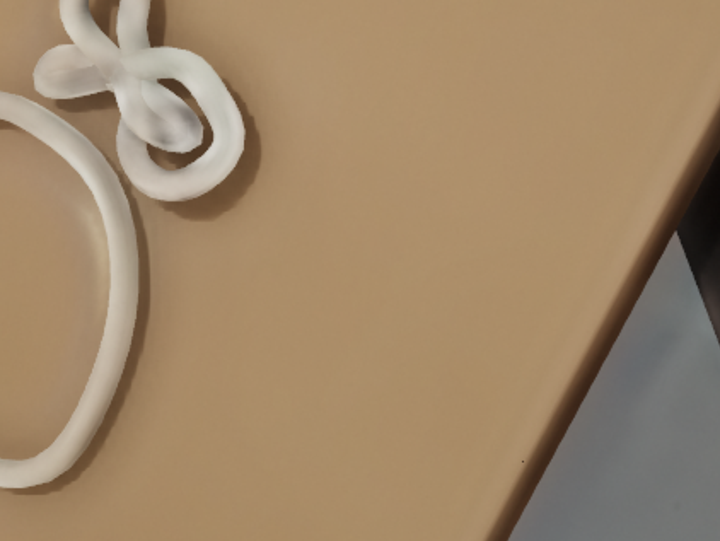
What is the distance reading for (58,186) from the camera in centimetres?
23.1

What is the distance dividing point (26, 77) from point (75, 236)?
0.02 metres

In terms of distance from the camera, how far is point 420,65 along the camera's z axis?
7.71 inches

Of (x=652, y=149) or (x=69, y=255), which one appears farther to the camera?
(x=69, y=255)

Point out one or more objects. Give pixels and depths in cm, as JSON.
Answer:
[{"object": "knotted rubber band", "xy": [156, 106], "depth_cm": 21.2}]

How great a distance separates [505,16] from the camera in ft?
0.62

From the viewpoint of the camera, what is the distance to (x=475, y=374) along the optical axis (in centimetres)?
19.2

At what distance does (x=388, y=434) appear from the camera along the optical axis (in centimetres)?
19.9

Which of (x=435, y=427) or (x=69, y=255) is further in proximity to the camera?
(x=69, y=255)

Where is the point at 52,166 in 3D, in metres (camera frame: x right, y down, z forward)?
(-0.034, -0.011, 0.231)

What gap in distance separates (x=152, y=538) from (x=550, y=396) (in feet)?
0.18

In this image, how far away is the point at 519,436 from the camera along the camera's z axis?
18.9 cm

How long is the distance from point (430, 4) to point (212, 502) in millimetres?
57

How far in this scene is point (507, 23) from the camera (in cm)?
18.9

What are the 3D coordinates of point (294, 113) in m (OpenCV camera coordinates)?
(-0.006, -0.015, 0.207)

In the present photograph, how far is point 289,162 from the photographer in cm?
20.7
